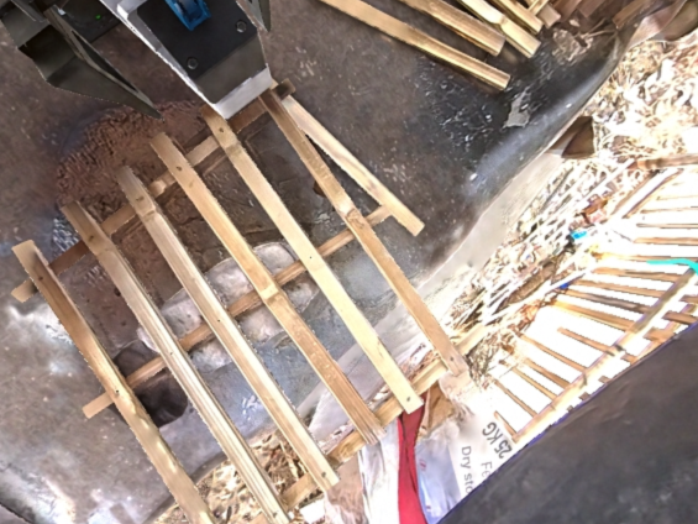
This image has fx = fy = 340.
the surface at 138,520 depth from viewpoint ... 23.3 inches
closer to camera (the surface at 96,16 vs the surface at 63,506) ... The surface at 96,16
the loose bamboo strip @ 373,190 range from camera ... 22.6 inches
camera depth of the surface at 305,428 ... 18.7 inches
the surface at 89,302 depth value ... 21.0 inches
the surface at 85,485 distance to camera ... 22.4 inches
